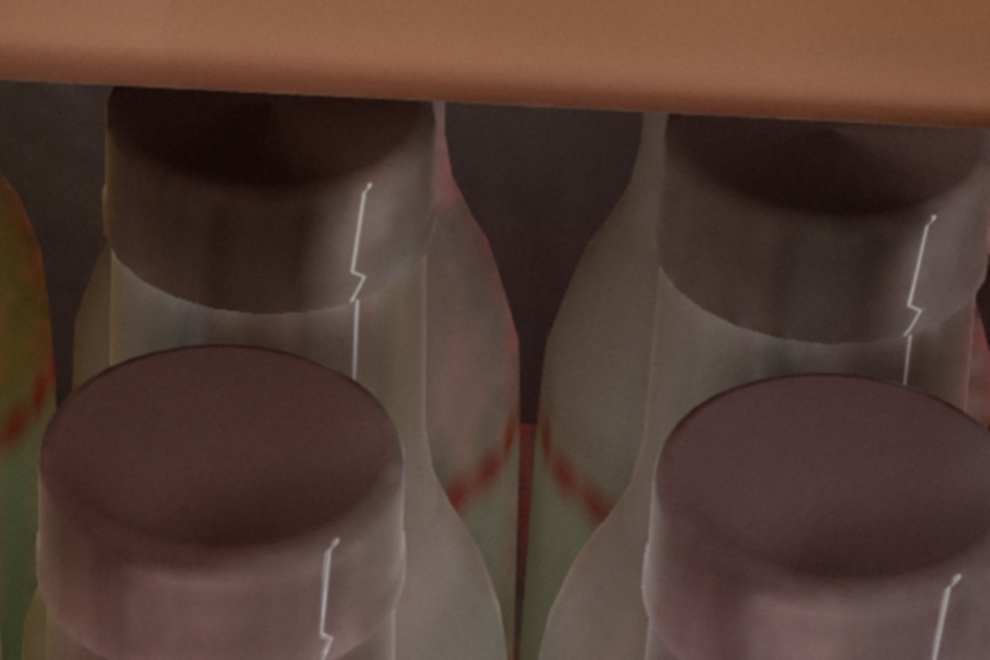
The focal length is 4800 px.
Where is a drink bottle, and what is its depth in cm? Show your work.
Pixel: (217, 477)
Opposite edges: (37, 554), (406, 554)
Size in the image = 406 - 37 = 369 px
Physical size ≈ 4.0 cm
Depth = focal length × physical size / size in the image = 4800 × 4.0 / 369 = 52.0 cm
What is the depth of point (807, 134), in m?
0.567
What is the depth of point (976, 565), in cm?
50.3
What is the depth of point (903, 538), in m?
0.505
